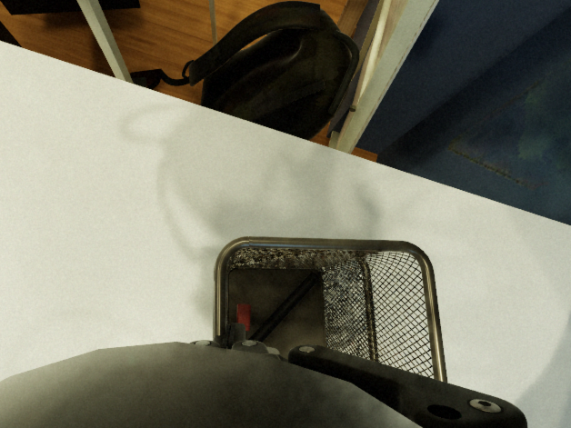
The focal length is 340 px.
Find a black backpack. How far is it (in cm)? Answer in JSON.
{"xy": [279, 65], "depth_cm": 75.6}
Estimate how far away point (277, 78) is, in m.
0.747
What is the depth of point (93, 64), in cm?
112.6
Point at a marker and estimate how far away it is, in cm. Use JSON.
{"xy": [302, 291], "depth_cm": 23.9}
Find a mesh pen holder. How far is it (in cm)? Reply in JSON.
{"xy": [269, 281], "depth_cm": 24.7}
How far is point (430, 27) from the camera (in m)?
0.630
